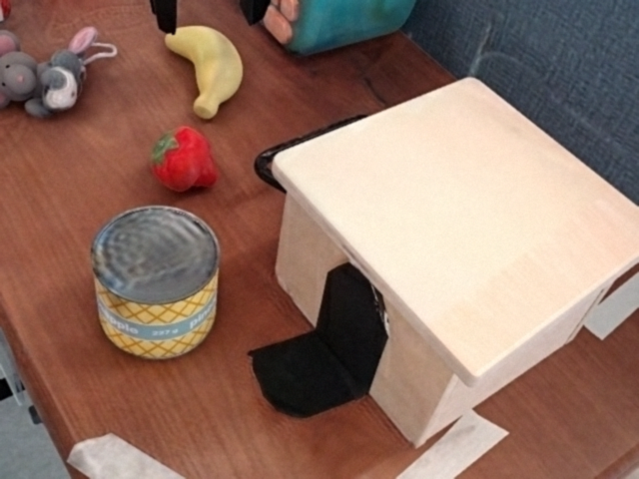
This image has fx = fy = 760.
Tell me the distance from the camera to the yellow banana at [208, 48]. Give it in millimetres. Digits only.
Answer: 554
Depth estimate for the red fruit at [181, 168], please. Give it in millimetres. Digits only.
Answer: 470
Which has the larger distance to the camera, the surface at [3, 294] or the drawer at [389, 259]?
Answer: surface at [3, 294]
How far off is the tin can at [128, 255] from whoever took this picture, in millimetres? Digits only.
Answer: 394
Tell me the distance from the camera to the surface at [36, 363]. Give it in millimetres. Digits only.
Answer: 403
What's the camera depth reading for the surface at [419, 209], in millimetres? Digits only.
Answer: 375
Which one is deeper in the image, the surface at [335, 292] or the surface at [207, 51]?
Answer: surface at [207, 51]
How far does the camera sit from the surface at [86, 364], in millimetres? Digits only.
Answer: 407
